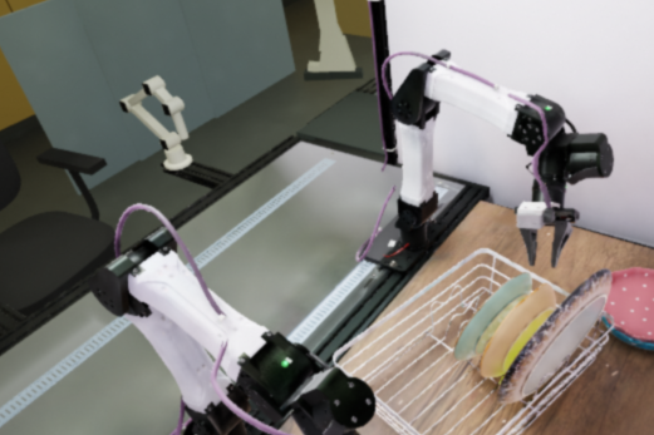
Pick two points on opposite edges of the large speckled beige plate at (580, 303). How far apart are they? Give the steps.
Real span: about 26.0 cm
Edge pixels: (501, 403), (611, 275)
Apparent span = sqrt((611 - 501)^2 + (403 - 275)^2) = 169 px
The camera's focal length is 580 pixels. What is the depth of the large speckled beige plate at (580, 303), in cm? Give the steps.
Depth = focal length * real span / apparent span = 580 * 26.0 / 169 = 89.2 cm
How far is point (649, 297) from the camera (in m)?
1.156
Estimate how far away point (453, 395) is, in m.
1.051
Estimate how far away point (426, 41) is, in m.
1.385
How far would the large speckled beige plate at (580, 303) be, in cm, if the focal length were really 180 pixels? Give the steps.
Depth = focal length * real span / apparent span = 180 * 26.0 / 169 = 27.7 cm
